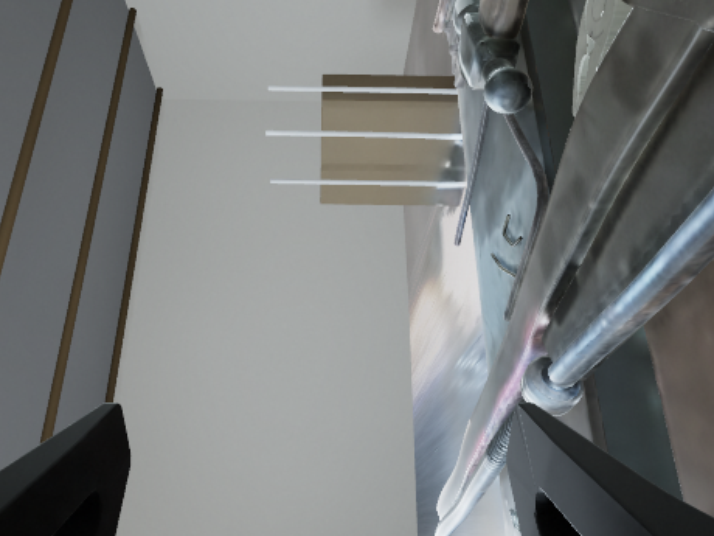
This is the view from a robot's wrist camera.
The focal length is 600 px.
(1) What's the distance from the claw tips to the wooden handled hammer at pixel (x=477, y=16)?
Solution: 34.7 centimeters.
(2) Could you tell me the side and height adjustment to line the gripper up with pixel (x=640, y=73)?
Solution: Right by 9.2 centimeters / up by 4.5 centimeters.
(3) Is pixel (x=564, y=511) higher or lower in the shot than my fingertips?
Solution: Lower.
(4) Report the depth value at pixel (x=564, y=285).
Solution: 24.8 centimeters.
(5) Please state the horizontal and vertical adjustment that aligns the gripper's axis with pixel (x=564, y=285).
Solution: Right by 9.9 centimeters / down by 4.6 centimeters.
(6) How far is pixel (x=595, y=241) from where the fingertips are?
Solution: 15.1 centimeters.
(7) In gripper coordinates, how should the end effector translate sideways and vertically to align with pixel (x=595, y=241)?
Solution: Right by 9.8 centimeters / down by 1.7 centimeters.
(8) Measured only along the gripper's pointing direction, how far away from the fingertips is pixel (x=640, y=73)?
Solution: 9.7 centimeters.
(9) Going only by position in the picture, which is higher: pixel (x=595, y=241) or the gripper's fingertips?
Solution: Pixel (x=595, y=241).
